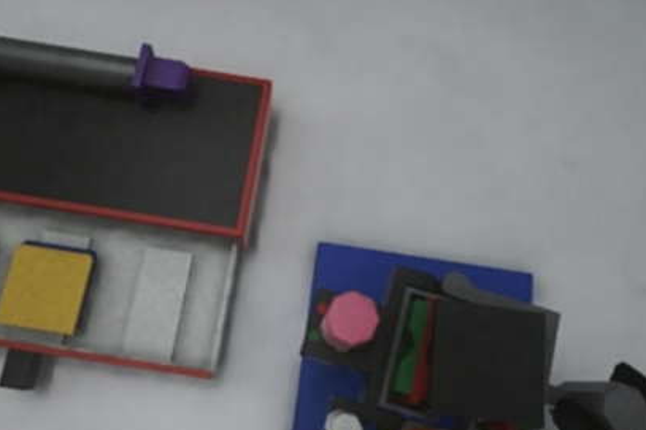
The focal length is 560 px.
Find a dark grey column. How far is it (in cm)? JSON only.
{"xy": [492, 362], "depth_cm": 22.7}
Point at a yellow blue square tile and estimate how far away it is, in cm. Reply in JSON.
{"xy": [59, 289], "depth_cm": 34.4}
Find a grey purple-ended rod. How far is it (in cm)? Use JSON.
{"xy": [54, 64], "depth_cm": 33.9}
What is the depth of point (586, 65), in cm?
43.8
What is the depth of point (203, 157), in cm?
35.2
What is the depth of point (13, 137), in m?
0.349
